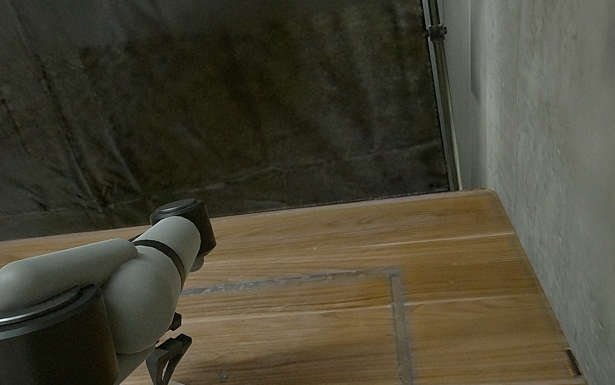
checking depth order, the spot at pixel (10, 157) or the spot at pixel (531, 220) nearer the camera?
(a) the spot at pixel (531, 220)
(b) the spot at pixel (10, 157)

a

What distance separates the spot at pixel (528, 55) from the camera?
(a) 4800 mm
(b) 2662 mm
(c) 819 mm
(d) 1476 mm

c

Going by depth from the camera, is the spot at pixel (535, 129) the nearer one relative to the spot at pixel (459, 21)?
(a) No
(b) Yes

b

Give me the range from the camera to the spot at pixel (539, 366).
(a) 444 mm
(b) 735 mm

b

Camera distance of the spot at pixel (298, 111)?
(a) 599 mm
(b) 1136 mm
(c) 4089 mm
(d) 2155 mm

b

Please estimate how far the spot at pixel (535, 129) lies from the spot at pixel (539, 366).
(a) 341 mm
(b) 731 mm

a

